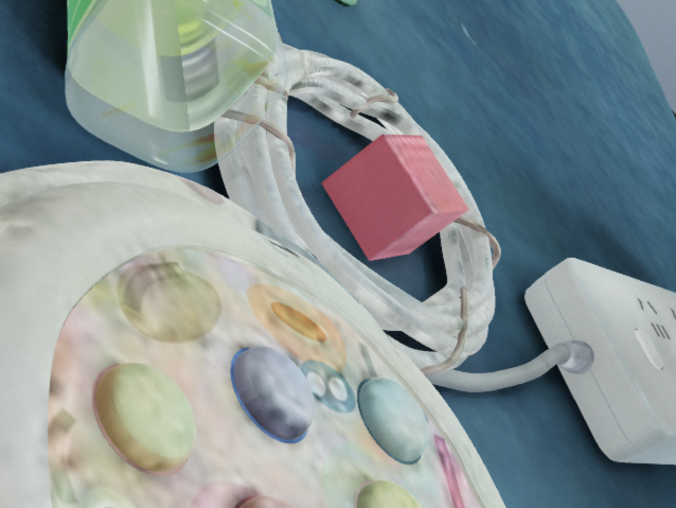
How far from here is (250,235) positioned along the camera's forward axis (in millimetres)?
298

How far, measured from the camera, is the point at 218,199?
13.13 inches

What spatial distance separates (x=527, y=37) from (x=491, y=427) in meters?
0.460

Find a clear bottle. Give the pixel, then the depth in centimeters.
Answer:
[199,51], 33.1 centimeters

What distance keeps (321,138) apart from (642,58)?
0.748 m

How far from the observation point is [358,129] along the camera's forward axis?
0.496 meters

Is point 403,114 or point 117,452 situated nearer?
point 117,452

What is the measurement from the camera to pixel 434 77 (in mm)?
633

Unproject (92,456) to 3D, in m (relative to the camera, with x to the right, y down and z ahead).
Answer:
(-0.044, 0.036, 0.210)

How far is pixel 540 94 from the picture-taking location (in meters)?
0.780

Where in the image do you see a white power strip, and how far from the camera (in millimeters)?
(616, 338), 517 millimeters

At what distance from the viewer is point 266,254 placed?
297 mm

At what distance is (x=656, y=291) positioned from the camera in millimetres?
608

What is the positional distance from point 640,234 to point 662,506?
0.898 feet

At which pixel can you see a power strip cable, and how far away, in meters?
[448,381], 0.426 meters

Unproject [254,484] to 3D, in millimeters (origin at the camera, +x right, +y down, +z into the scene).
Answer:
(-17, 47, 241)

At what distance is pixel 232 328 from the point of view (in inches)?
10.53

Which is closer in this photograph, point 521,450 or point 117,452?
point 117,452

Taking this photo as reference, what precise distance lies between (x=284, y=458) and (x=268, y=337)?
34 millimetres

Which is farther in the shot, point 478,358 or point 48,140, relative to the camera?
point 478,358

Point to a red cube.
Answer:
(383,204)
